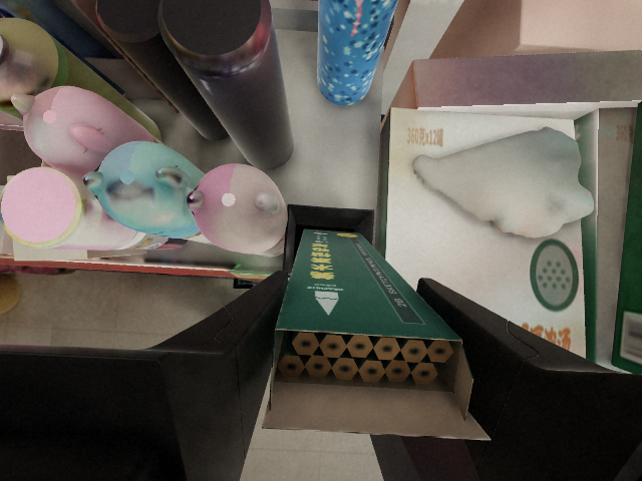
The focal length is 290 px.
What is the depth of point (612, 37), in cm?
32.4
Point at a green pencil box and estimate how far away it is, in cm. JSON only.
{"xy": [392, 384], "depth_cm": 7.9}
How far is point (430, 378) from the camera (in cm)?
7.9
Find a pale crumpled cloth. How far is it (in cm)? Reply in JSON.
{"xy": [488, 174], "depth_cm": 27.4}
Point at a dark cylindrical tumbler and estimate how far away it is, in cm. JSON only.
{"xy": [257, 119], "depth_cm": 22.1}
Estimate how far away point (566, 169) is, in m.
0.27
